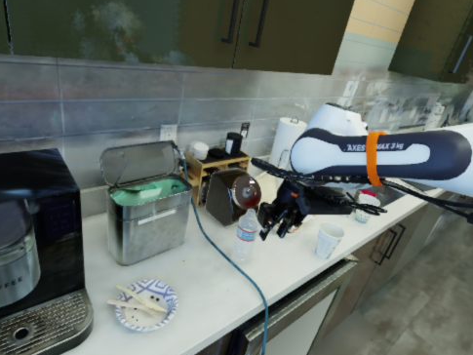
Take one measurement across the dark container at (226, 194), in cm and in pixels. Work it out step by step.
True size ≈ 21.9 cm
Edge pixels: (225, 227), (228, 168)
Size in the image = √((228 - 225)² + (227 - 168)²) = 59 px
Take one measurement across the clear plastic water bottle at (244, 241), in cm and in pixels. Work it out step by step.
True size ≈ 18.7 cm
Edge pixels: (240, 263), (252, 208)
Size in the image = √((252 - 240)² + (263 - 208)²) = 56 px
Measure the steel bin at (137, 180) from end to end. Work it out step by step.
True size ≈ 35.4 cm
Edge pixels: (143, 143), (154, 256)
Size in the image = √((154 - 143)² + (256 - 143)²) = 114 px
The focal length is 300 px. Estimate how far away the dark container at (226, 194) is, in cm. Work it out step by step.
Depth = focal length × true size / size in the image = 300 × 21.9 / 59 = 111.4 cm
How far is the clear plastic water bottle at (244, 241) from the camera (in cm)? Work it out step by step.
Depth = focal length × true size / size in the image = 300 × 18.7 / 56 = 100.2 cm
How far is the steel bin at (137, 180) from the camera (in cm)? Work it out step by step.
Depth = focal length × true size / size in the image = 300 × 35.4 / 114 = 93.2 cm
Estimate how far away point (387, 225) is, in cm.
136.9
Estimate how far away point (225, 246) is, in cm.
103.9
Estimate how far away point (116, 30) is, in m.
0.55
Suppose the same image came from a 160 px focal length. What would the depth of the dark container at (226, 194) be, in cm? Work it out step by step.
Depth = focal length × true size / size in the image = 160 × 21.9 / 59 = 59.4 cm
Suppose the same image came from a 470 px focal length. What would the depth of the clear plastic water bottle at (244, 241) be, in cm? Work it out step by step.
Depth = focal length × true size / size in the image = 470 × 18.7 / 56 = 156.9 cm
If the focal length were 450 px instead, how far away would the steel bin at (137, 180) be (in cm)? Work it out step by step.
Depth = focal length × true size / size in the image = 450 × 35.4 / 114 = 139.7 cm
